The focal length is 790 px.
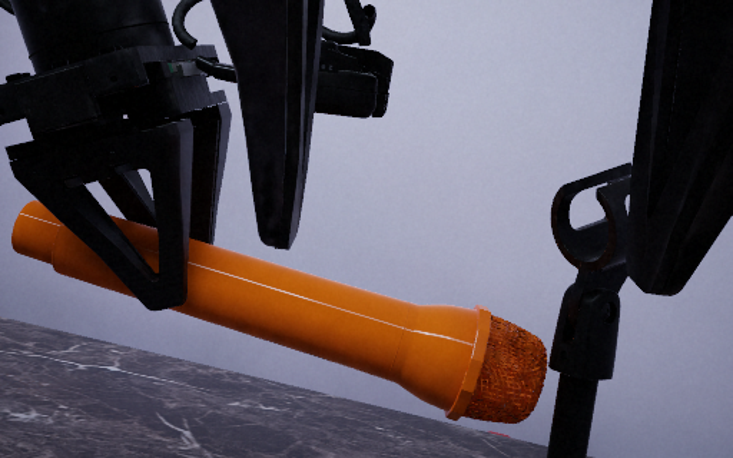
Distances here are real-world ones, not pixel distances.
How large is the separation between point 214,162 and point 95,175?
0.202 ft

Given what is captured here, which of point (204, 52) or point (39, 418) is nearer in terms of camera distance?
point (204, 52)

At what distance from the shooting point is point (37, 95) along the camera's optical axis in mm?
279

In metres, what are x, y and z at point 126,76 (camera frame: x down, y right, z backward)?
(-0.053, -0.084, -0.275)

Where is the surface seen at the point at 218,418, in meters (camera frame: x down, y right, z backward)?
(0.150, -0.117, -0.620)

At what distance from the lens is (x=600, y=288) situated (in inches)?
12.73

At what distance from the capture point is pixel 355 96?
0.987 ft

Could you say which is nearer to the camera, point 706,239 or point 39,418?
point 706,239

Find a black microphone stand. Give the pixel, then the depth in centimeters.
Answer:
(591, 338), 31.7 centimeters

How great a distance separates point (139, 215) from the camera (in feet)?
1.172

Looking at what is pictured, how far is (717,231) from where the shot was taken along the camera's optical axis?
13.1cm

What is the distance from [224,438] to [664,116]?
489 mm

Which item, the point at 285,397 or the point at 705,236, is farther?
the point at 285,397

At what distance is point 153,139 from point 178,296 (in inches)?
2.76

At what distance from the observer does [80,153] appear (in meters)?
0.295

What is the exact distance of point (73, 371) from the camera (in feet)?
2.273

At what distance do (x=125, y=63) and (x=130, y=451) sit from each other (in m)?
0.329

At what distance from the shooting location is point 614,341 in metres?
0.325

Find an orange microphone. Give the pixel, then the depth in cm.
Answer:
(504, 361), 32.2 cm
